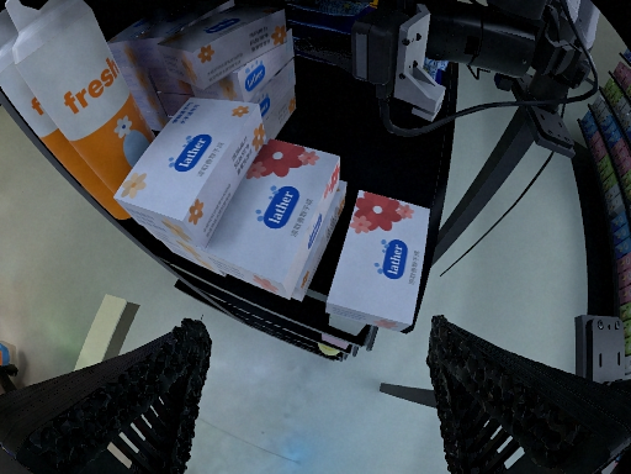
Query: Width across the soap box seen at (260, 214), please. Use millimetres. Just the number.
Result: 62
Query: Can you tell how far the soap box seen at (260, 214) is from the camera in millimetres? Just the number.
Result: 174
